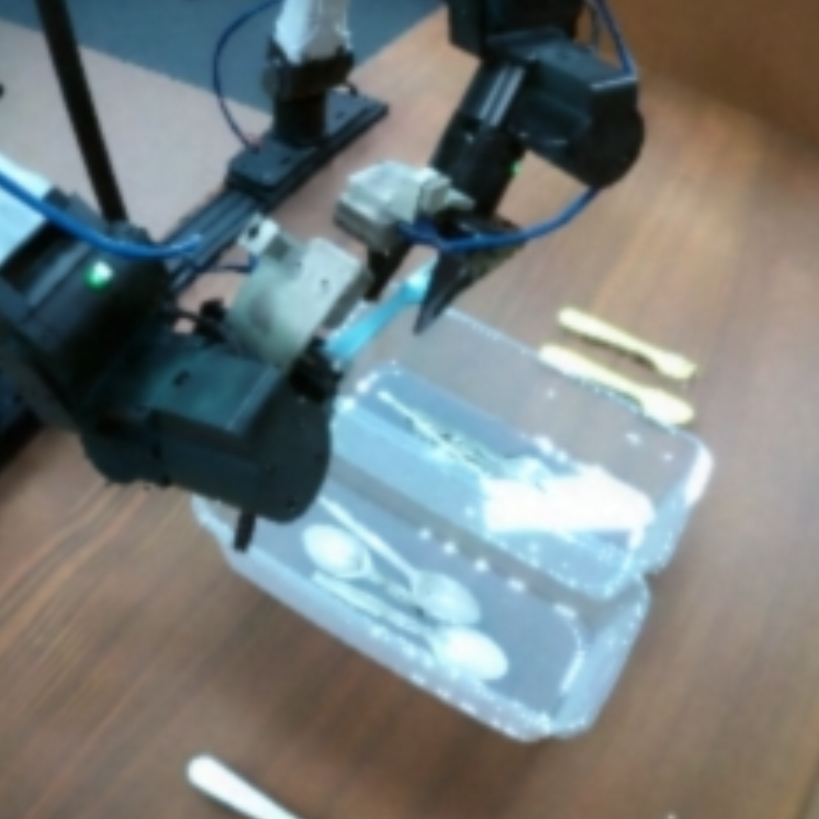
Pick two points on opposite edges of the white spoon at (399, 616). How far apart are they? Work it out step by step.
Physical span ≈ 16.8 cm
Opposite edges: (315, 575), (507, 670)
Span in pixels = √((507 - 315)² + (670 - 575)²) = 214 px
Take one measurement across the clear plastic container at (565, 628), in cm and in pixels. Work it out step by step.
Physical span ≈ 14.8 cm
Opposite edges: (367, 655), (465, 479)
Span in pixels = √((465 - 367)² + (655 - 479)²) = 201 px
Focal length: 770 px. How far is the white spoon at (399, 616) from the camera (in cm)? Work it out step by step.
Depth = focal length · physical span / span in pixels = 770 · 16.8 / 214 = 60.4 cm
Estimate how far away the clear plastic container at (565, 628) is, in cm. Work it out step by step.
Depth = focal length · physical span / span in pixels = 770 · 14.8 / 201 = 56.7 cm
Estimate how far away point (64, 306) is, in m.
0.29
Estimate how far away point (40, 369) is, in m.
0.29
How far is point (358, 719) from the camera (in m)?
0.53
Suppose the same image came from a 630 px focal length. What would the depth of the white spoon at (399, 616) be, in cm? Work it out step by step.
Depth = focal length · physical span / span in pixels = 630 · 16.8 / 214 = 49.5 cm
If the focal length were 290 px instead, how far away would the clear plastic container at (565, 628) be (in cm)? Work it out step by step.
Depth = focal length · physical span / span in pixels = 290 · 14.8 / 201 = 21.4 cm
